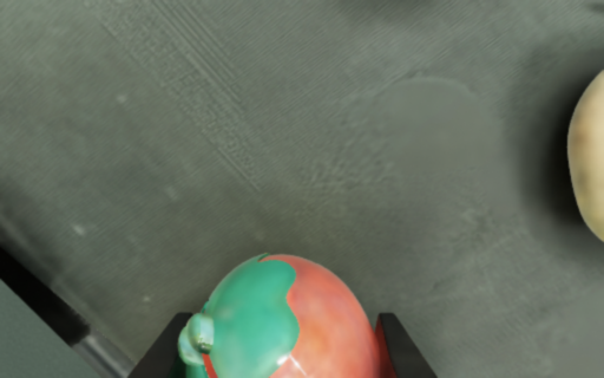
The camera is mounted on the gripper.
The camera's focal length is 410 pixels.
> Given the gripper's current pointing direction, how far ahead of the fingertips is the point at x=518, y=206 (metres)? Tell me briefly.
0.040 m more.
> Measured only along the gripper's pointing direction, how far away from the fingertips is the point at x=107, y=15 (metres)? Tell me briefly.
0.072 m ahead.
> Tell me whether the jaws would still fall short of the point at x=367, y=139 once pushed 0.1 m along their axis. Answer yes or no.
no
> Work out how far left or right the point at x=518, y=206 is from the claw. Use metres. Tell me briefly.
0.078 m right, more or less.
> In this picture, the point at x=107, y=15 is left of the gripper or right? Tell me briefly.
For the point at x=107, y=15, it's left.
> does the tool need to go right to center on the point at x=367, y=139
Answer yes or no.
yes
